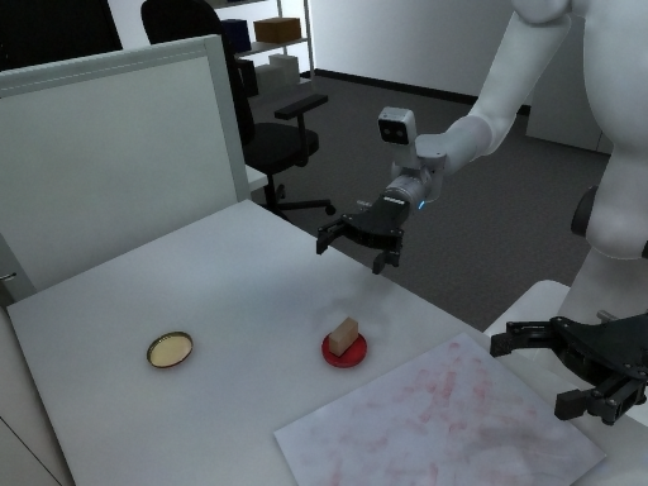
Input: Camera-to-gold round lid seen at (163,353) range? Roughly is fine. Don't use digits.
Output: twenty-four inches
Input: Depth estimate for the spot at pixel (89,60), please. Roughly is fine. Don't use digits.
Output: twenty-seven inches
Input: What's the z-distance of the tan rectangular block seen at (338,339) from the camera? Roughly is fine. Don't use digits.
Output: twenty-two inches
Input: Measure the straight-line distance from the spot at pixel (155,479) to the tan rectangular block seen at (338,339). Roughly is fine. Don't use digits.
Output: ten inches
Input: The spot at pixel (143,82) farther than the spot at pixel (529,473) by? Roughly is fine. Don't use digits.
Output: twelve inches
